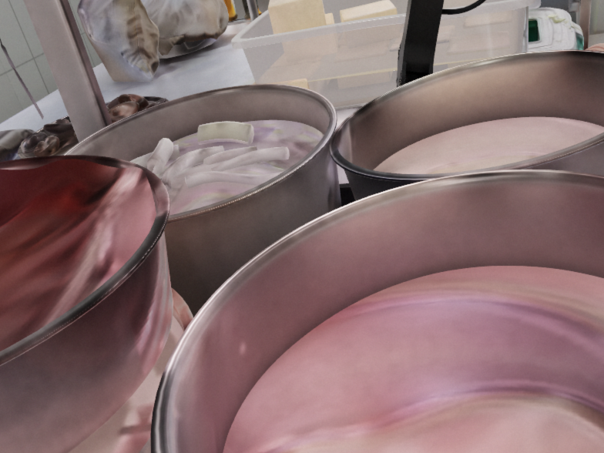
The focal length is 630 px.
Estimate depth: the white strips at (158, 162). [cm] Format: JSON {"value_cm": 44.7}
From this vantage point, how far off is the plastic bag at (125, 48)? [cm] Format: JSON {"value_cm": 118.1}
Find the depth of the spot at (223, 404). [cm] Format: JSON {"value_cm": 25.7}
